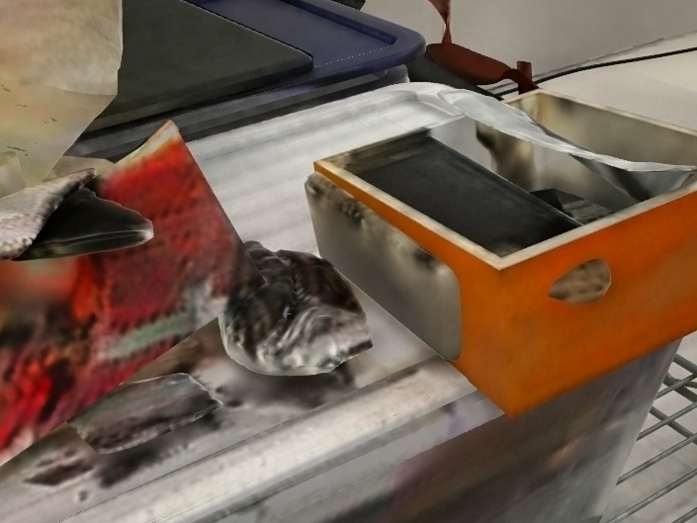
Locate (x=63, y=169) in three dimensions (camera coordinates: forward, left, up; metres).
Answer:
(0.411, 0.136, 0.044)

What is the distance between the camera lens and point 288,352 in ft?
1.042

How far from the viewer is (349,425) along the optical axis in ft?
1.011

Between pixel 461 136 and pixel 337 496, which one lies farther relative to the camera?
pixel 461 136

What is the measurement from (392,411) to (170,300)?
9.1cm

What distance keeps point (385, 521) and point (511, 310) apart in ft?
0.405

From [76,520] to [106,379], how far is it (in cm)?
5.3

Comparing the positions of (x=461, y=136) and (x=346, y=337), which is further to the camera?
(x=461, y=136)

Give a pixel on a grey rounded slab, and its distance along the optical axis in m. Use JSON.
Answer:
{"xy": [414, 288], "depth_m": 0.329}

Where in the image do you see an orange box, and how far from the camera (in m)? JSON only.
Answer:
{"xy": [667, 203], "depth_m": 0.311}

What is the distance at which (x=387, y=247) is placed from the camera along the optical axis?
33.7 cm

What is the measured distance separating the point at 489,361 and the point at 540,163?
0.169 meters

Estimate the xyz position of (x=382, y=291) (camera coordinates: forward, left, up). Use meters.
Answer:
(0.353, -0.013, -0.012)

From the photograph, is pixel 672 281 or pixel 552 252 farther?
pixel 672 281

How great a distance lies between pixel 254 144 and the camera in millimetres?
533

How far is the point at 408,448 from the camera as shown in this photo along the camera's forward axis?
31.6 cm

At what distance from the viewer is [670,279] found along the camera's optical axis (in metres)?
0.327

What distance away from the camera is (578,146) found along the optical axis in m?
0.361

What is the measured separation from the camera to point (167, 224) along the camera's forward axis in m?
0.321
